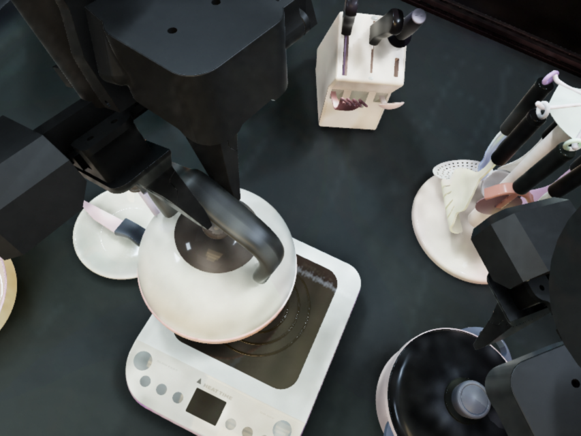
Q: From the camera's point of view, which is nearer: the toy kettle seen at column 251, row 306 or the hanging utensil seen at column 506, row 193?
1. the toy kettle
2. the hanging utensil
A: 1.
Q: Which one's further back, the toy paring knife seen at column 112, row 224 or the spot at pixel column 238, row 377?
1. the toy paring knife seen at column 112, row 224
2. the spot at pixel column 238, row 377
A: 1.
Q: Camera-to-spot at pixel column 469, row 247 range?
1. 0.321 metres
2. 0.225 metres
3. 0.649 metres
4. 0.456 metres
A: 4.
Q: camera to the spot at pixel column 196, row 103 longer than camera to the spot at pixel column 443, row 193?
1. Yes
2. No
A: 2.
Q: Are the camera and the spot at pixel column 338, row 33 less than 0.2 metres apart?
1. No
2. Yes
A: 1.
